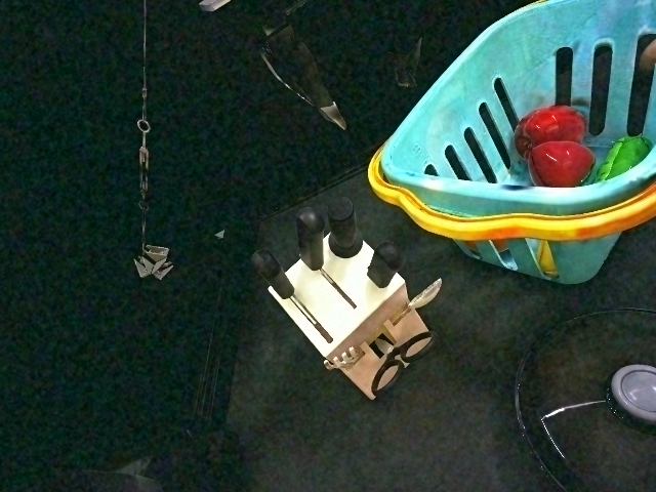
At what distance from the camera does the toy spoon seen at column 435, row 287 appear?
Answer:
Around 21.8cm
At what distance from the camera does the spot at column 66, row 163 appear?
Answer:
Around 50.7cm
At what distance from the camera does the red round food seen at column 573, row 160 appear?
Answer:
Around 30.3cm
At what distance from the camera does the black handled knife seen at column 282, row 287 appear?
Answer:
Around 20.3cm
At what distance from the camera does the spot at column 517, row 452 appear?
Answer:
Around 23.2cm
